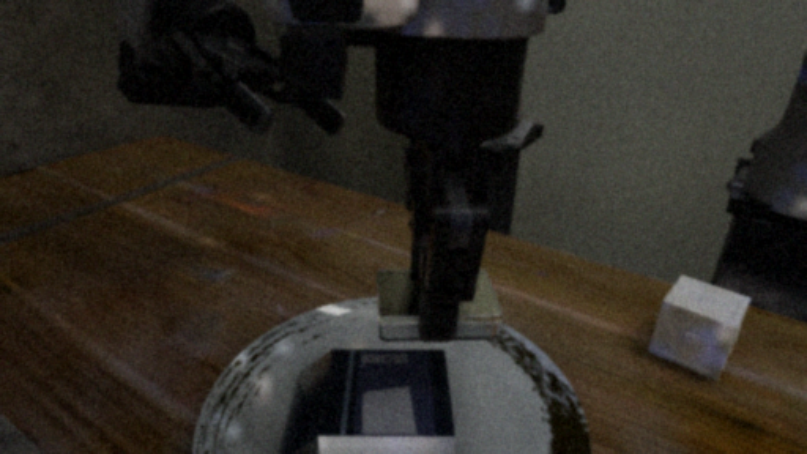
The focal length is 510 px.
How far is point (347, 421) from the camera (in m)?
0.311
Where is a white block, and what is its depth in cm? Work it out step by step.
Pixel: (702, 341)
Opposite edges: (684, 367), (711, 285)
Span in pixels = √((711 - 684)² + (367 - 285)²) = 86 px
Physical span ≈ 7.2 cm
Depth = focal length × physical span / span in pixels = 510 × 7.2 / 86 = 42.7 cm
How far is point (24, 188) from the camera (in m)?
0.727
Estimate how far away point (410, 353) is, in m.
0.367
